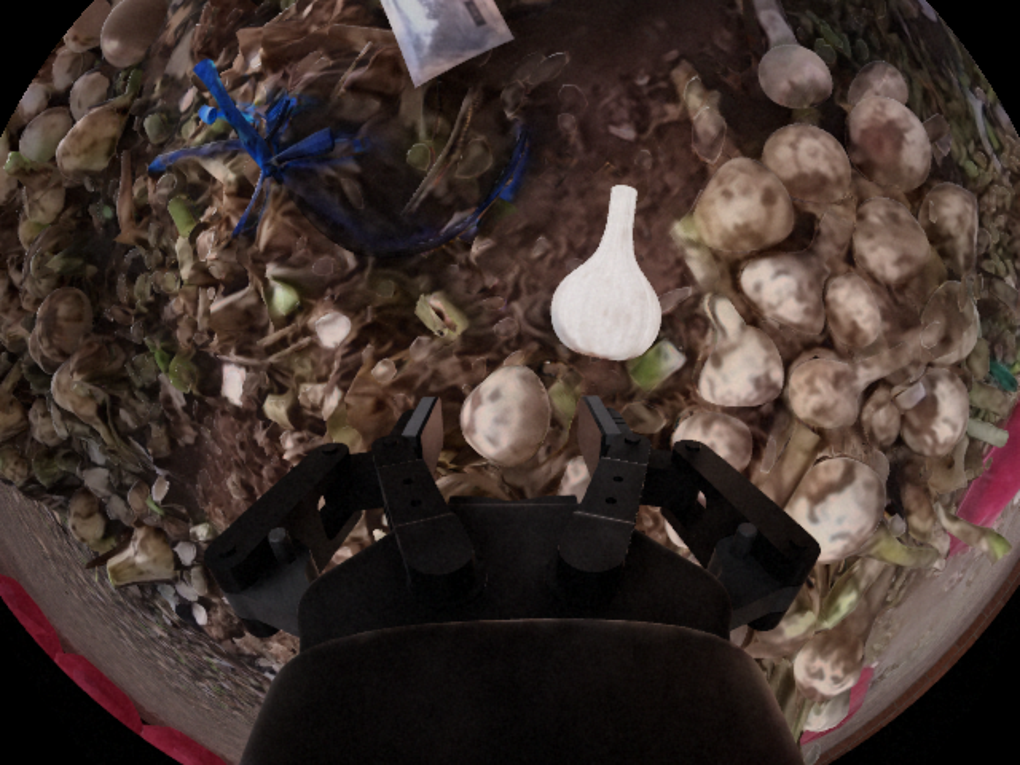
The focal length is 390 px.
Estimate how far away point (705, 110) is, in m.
0.145
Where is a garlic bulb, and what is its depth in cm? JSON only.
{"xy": [520, 410], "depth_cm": 15.3}
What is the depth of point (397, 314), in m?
0.189
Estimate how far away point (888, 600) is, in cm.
32.6
